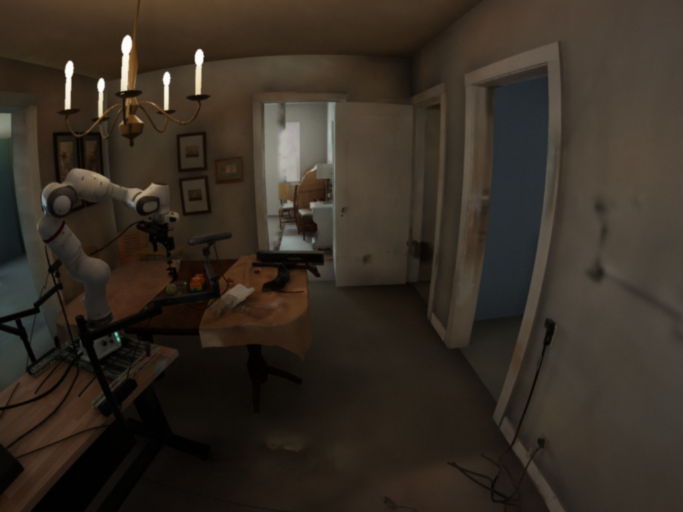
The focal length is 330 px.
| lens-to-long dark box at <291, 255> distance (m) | 2.2 |
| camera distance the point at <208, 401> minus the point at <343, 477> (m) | 0.5 |
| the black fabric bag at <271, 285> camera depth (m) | 1.7 |
